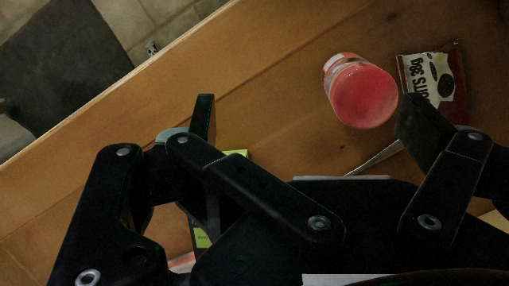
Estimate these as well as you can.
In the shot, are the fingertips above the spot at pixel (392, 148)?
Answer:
yes
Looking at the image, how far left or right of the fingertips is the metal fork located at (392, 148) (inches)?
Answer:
right 5.8 inches
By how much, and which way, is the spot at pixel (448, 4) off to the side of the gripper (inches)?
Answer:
right 7.4 inches
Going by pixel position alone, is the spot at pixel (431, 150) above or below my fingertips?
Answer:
below
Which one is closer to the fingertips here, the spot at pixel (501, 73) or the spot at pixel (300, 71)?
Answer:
the spot at pixel (300, 71)
